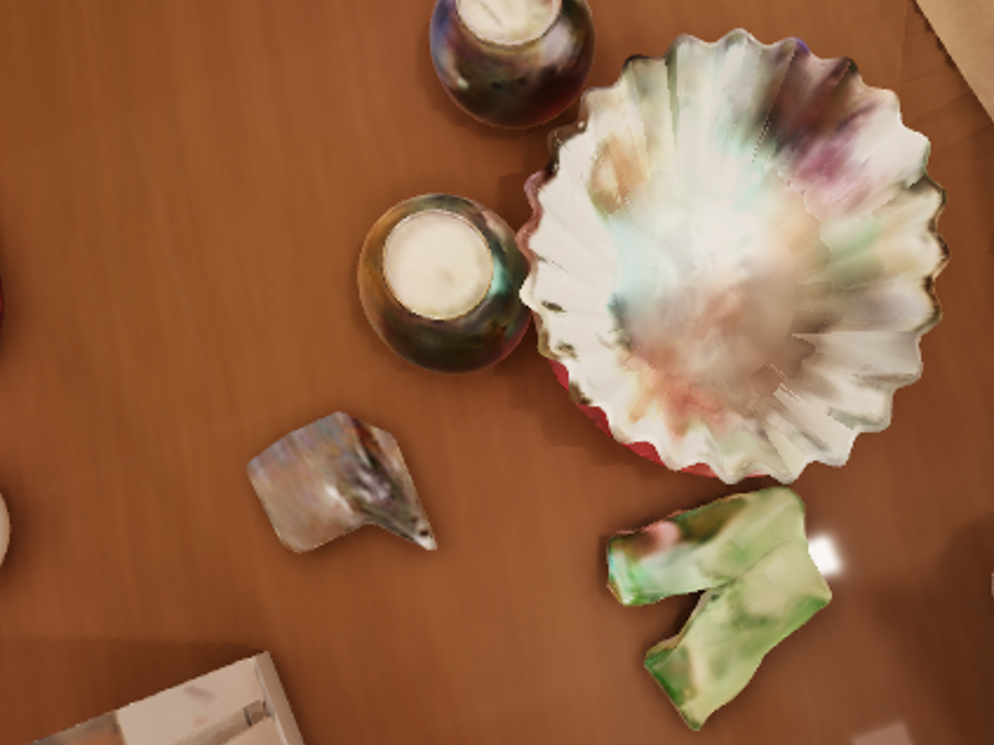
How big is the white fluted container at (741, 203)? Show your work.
Real span ≈ 15.0 cm
Edge pixels: (699, 460), (765, 44)
Span in pixels = √((765 − 699)² + (460 − 44)²) = 421 px
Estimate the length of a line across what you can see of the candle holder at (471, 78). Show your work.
Real span ≈ 6.6 cm
Edge pixels: (430, 50), (594, 50)
Span in pixels = 594 − 430 = 164 px
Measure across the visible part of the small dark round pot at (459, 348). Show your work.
Real span ≈ 7.0 cm
Edge pixels: (436, 193), (452, 375)
Span in pixels = √((452 − 436)² + (375 − 193)²) = 183 px
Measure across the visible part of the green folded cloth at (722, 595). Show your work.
Real span ≈ 6.8 cm
Edge pixels: (693, 510), (751, 678)
Span in pixels = √((751 − 693)² + (678 − 510)²) = 178 px
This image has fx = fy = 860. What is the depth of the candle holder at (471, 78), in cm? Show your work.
Distance = focal length × real span / span in pixels = 860 × 6.6 / 164 = 34.6 cm
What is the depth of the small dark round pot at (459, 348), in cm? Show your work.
Distance = focal length × real span / span in pixels = 860 × 7.0 / 183 = 32.9 cm
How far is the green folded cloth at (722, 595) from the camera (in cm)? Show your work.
Distance = focal length × real span / span in pixels = 860 × 6.8 / 178 = 32.9 cm
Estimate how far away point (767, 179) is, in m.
0.344
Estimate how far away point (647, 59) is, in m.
0.307
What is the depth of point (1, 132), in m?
0.399
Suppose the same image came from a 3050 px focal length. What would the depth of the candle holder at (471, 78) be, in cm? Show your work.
Distance = focal length × real span / span in pixels = 3050 × 6.6 / 164 = 122.7 cm
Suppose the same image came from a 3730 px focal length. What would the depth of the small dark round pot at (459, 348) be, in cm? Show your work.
Distance = focal length × real span / span in pixels = 3730 × 7.0 / 183 = 142.7 cm
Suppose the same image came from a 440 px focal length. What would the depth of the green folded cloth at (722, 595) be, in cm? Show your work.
Distance = focal length × real span / span in pixels = 440 × 6.8 / 178 = 16.8 cm
